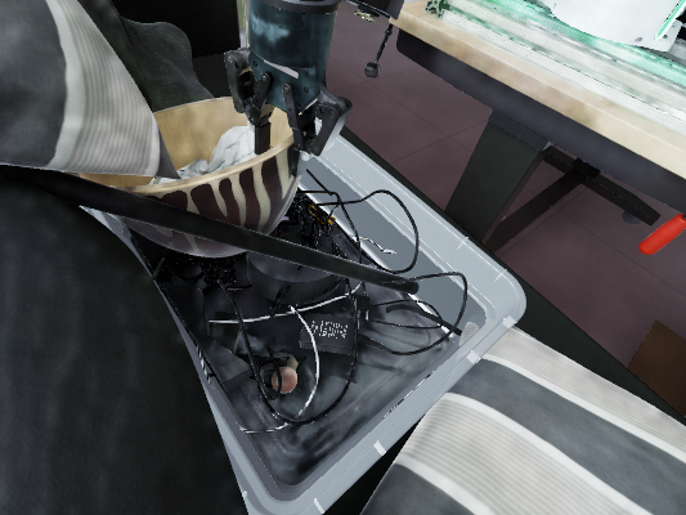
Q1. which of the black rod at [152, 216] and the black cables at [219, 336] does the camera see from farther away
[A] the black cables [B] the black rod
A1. [A] the black cables

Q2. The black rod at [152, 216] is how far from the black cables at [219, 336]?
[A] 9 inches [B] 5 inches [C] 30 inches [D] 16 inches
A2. [A] 9 inches

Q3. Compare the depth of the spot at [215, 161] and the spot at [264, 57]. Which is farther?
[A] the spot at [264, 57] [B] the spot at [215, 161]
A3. [B] the spot at [215, 161]

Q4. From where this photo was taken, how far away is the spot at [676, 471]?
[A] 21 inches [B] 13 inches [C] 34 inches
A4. [B] 13 inches

